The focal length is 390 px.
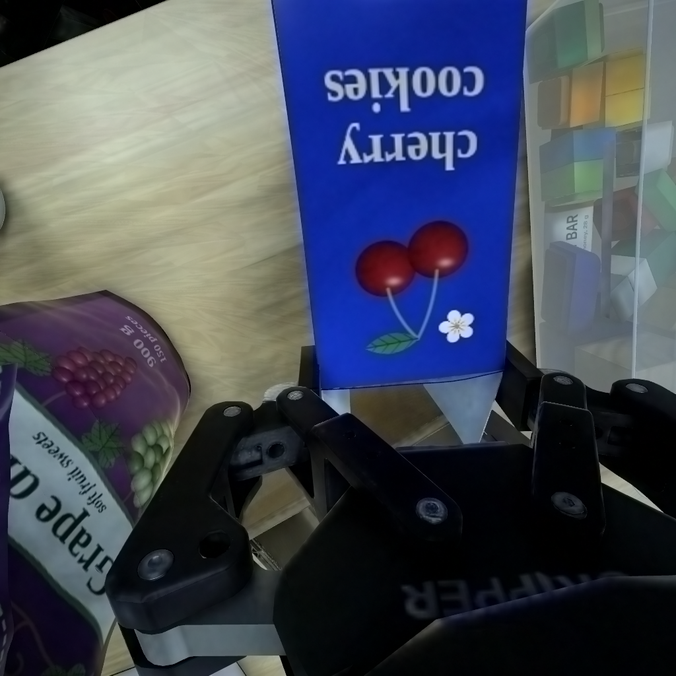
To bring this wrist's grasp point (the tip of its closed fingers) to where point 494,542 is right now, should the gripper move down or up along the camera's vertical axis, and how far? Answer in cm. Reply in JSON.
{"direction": "down", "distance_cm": 3.1}

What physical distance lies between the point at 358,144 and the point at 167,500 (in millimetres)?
104

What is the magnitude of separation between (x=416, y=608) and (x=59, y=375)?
0.662 ft

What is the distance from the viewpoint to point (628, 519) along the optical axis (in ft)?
0.25

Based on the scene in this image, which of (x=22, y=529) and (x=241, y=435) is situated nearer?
(x=241, y=435)

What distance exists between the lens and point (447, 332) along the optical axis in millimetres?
137

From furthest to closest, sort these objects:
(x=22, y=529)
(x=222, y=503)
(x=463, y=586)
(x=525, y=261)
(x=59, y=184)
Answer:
(x=525, y=261), (x=59, y=184), (x=22, y=529), (x=222, y=503), (x=463, y=586)

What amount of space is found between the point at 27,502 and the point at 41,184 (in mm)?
207

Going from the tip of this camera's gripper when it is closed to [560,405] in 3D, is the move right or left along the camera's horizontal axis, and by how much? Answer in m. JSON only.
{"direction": "right", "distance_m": 0.031}

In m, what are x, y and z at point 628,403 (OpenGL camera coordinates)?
(0.083, -0.019, -0.111)

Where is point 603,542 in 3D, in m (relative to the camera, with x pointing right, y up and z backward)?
(0.048, -0.037, -0.071)

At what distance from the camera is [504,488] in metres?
0.08

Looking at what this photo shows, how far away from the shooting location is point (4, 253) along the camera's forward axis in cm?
27.1

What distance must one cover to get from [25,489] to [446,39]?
0.23 meters

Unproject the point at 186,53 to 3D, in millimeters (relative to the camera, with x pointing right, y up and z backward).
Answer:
(-96, 181, -248)

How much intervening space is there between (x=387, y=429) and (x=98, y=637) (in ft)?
0.59

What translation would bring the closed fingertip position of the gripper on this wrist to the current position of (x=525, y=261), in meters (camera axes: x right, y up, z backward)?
(0.125, 0.069, -0.146)

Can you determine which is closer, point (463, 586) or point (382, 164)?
point (463, 586)

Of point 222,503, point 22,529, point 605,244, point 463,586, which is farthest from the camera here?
point 605,244

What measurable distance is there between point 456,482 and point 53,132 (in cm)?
31.6

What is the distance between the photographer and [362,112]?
110mm

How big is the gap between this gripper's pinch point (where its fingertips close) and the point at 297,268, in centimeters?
15.2

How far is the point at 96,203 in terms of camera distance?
0.27m

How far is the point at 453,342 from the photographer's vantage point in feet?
0.45

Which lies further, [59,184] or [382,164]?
[59,184]

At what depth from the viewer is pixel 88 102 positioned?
0.25 metres

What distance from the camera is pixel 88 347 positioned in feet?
0.72
